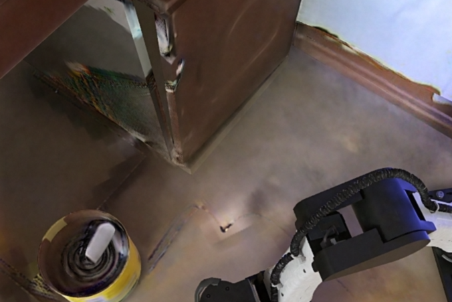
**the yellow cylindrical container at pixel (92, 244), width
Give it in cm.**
The width of the yellow cylindrical container at pixel (92, 244) is about 16.2 cm.

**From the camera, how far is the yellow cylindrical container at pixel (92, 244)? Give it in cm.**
The image puts the yellow cylindrical container at pixel (92, 244) at a depth of 87.3 cm.

